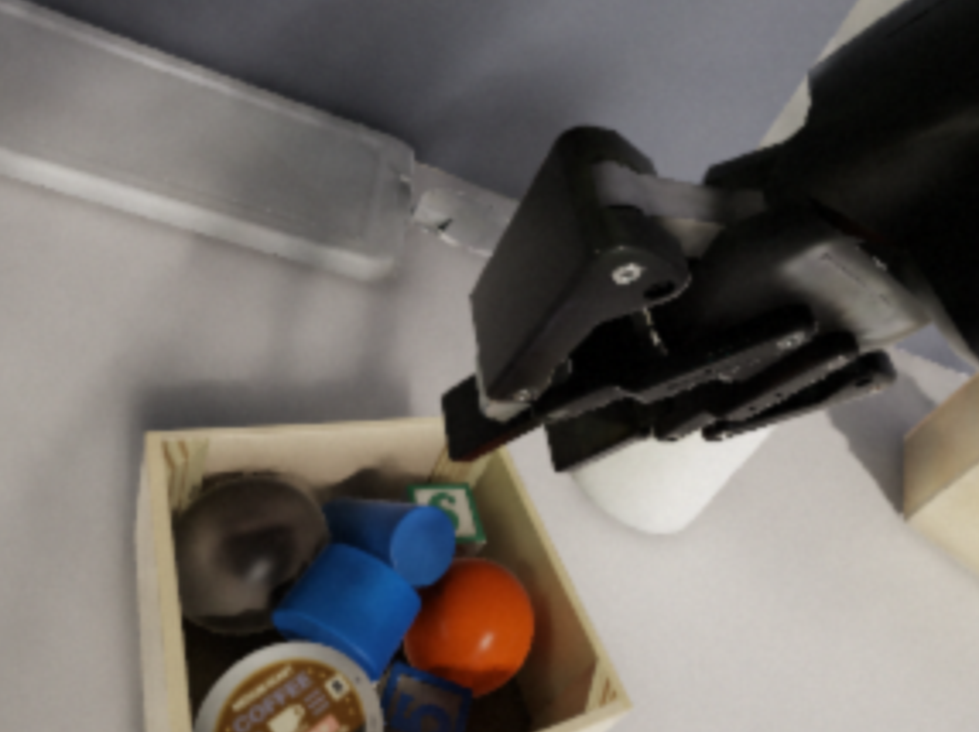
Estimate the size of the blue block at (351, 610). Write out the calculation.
True size ≈ 3.8 cm
Edge pixels: (298, 579), (400, 639)
Size in the image = √((400 - 298)² + (639 - 579)²) = 118 px
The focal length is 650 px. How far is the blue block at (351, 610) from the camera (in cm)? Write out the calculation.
Distance = focal length · true size / size in the image = 650 · 3.8 / 118 = 20.9 cm
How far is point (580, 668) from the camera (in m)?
0.232
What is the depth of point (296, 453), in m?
0.246
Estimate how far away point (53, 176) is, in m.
0.356
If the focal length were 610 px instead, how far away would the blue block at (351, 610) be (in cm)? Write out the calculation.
Distance = focal length · true size / size in the image = 610 · 3.8 / 118 = 19.6 cm
